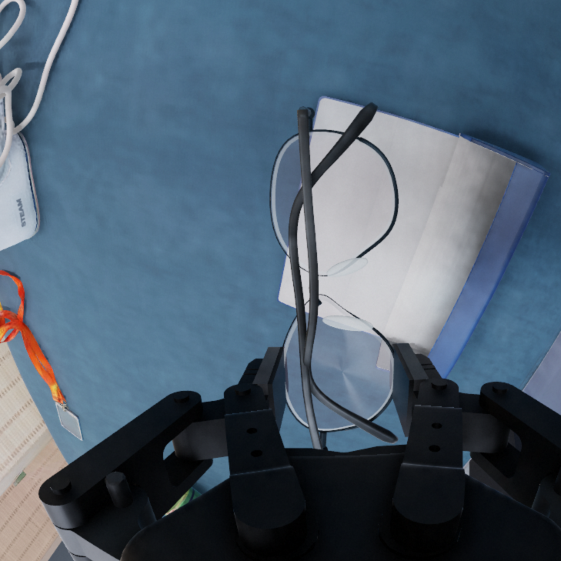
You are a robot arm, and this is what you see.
The depth of the spot at (505, 485) is 0.08 metres.
From the lens, the orange lanyard at pixel (55, 391) is about 0.54 metres away.
Relative to the camera, the glasses at pixel (315, 358) sits at a depth of 0.15 metres.
distance from the glasses at pixel (315, 358) to the orange lanyard at pixel (55, 391) is roughly 0.57 metres
